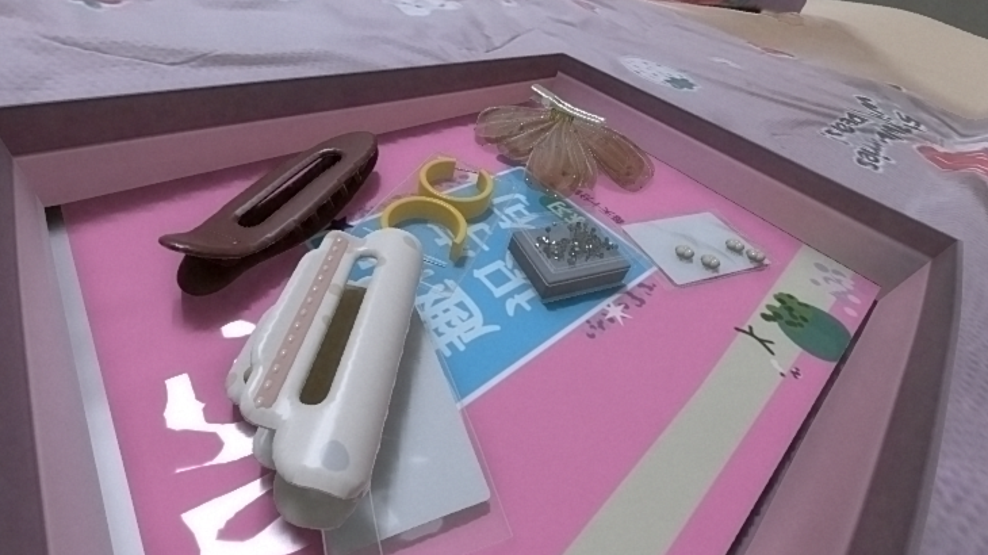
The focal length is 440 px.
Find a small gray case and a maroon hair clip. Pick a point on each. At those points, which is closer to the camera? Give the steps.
Small gray case: at (586, 259), depth ≈ 17.2 cm
Maroon hair clip: at (214, 264), depth ≈ 15.1 cm
Compare the depths: 15.1 < 17.2
Answer: maroon hair clip
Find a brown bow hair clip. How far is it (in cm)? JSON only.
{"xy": [554, 169], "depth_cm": 21.4}
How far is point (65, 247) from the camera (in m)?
0.159
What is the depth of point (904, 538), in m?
0.088
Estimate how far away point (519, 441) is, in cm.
13.1
